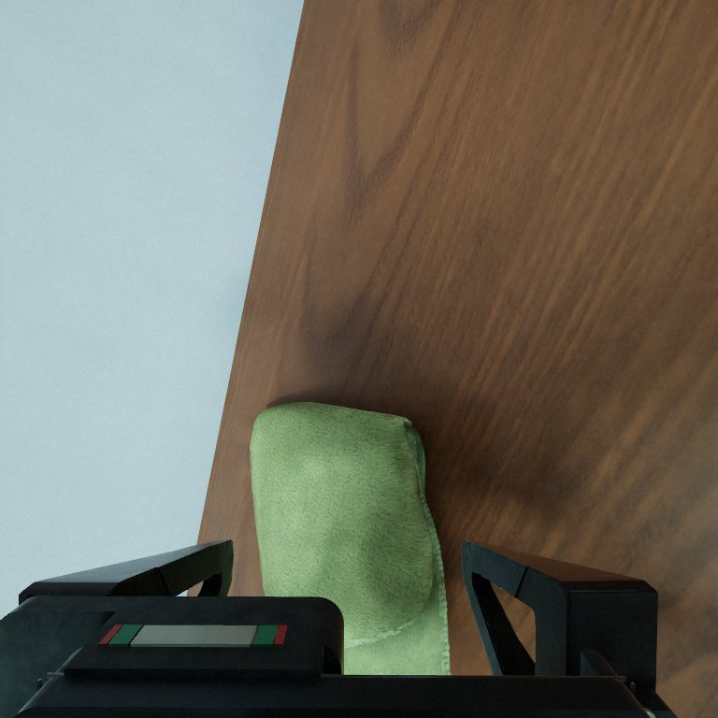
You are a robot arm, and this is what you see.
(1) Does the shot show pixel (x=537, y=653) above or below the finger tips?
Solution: below
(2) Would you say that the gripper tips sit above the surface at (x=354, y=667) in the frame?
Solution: yep
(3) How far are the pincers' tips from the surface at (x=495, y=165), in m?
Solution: 0.198
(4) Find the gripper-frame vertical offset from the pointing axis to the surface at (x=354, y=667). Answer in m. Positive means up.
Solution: -0.097
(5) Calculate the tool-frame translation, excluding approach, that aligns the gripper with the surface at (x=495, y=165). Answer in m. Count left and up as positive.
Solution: [-0.073, 0.179]
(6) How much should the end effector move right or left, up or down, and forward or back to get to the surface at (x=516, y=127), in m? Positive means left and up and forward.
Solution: [-0.081, 0.194, 0.039]
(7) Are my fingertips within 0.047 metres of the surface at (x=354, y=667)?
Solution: nope
